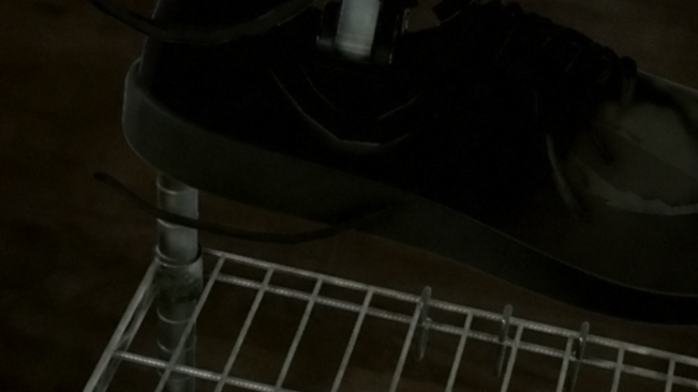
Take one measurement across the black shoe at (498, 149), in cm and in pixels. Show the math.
Physical size ≈ 10.9 cm
Endpoints: (473, 269), (528, 13)
Size in pixels = √((528 - 473)² + (269 - 13)²) = 262 px
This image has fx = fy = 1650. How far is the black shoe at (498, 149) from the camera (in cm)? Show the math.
Distance = focal length · physical size / size in pixels = 1650 · 10.9 / 262 = 68.6 cm
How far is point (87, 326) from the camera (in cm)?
171.4
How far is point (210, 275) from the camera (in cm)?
97.8
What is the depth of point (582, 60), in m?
0.643
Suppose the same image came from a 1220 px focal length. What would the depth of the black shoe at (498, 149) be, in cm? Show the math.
Distance = focal length · physical size / size in pixels = 1220 · 10.9 / 262 = 50.8 cm
